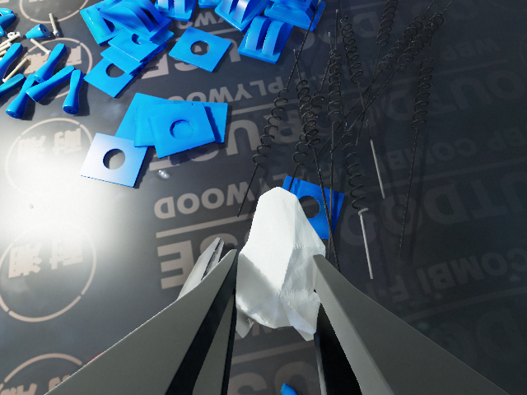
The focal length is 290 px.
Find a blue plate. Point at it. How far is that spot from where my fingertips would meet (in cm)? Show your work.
Where the fingertips would meet: at (273, 262), depth ≈ 11.5 cm
Blue plate: at (201, 117), depth ≈ 20.8 cm
Ahead = object depth - fingertip depth = 20.8 - 11.5 = 9.3 cm
Right of the fingertips ≈ -4.9 cm
Down from the fingertips ≈ -8.4 cm
Distance = sqrt(ahead^2 + right^2 + down^2) = sqrt(9.3^2 + (-4.9)^2 + (-8.4)^2) = 13.5 cm
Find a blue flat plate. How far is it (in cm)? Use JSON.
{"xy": [109, 88], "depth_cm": 22.5}
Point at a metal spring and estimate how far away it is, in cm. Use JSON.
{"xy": [430, 59], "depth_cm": 21.8}
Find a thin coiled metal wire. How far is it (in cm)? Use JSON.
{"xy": [334, 111], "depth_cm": 20.1}
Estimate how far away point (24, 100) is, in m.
0.22
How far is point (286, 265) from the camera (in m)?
0.10
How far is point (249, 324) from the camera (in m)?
0.11
